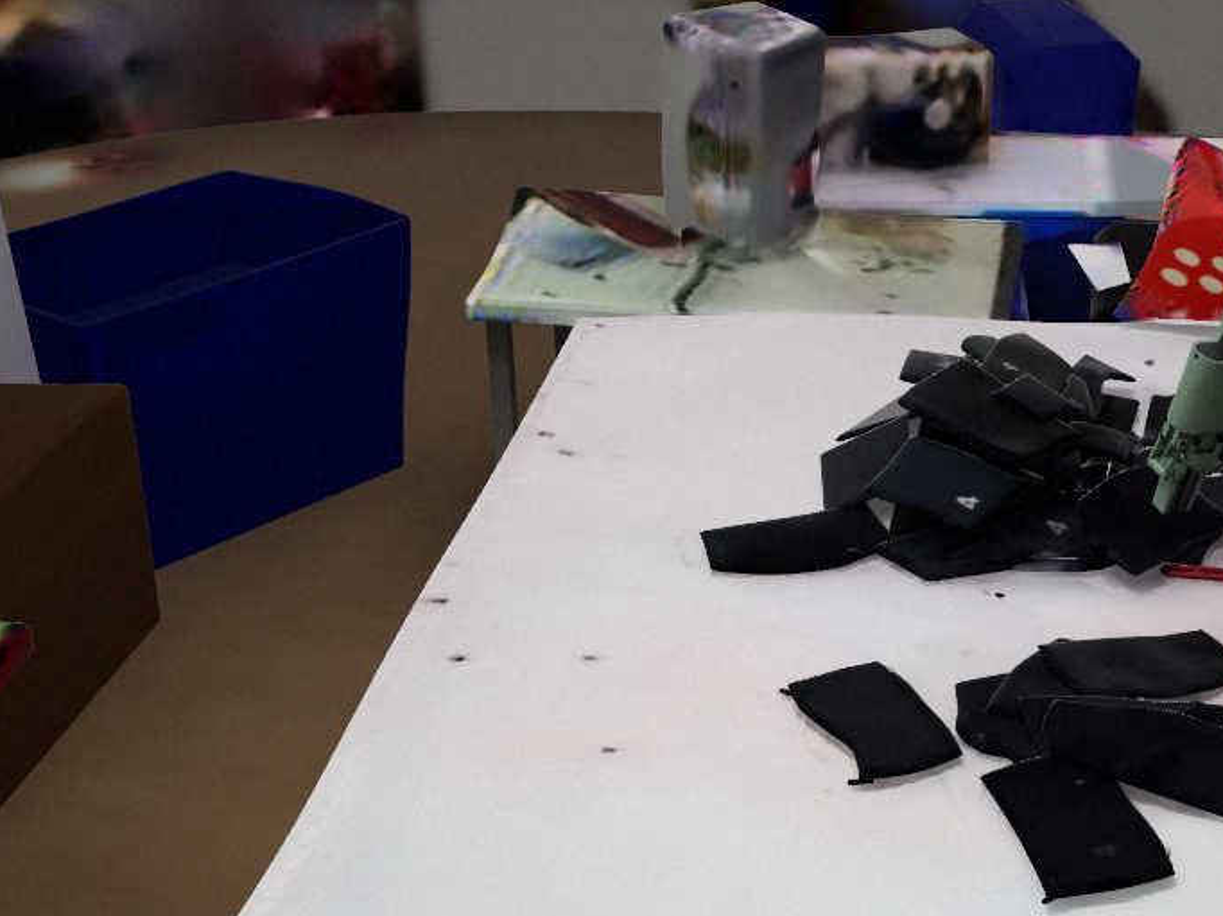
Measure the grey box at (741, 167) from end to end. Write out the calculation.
Physical size ≈ 47.2 cm
Edges: (740, 257), (745, 2)
Size in pixels = √((745 - 740)² + (257 - 2)²) = 255 px
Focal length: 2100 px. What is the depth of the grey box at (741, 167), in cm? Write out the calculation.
Depth = focal length · physical size / size in pixels = 2100 · 47.2 / 255 = 388.7 cm
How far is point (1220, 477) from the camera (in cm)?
291.3
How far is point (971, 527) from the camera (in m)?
2.75
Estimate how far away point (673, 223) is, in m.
3.91
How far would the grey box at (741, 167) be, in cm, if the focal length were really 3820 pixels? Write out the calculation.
Depth = focal length · physical size / size in pixels = 3820 · 47.2 / 255 = 707.1 cm
